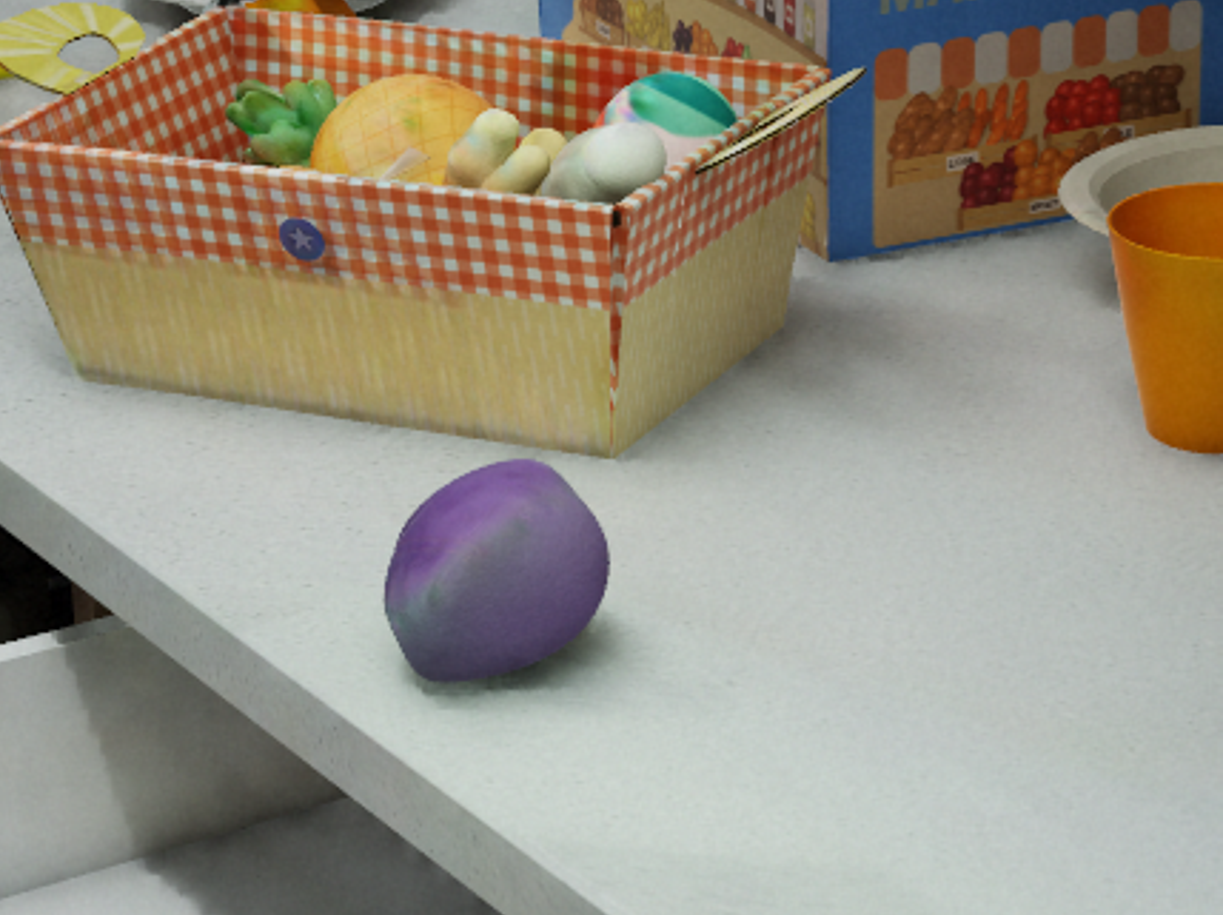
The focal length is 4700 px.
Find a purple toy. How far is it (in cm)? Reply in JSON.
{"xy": [483, 537], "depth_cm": 144.3}
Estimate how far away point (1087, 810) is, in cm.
137.4
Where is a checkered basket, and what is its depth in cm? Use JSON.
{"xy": [394, 346], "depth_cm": 165.4}
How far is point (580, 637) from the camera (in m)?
1.502
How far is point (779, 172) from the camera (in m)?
1.705
